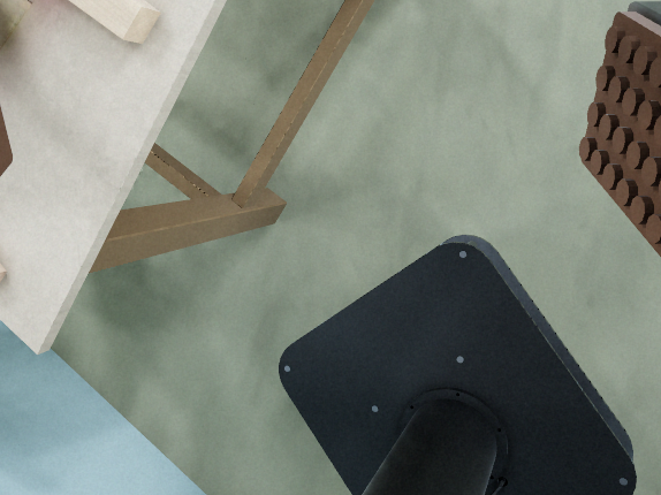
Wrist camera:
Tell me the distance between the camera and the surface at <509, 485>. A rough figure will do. roughly 1.2 m
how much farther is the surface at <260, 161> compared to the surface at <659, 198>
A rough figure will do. roughly 1.4 m
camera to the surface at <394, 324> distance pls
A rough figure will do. roughly 1.2 m
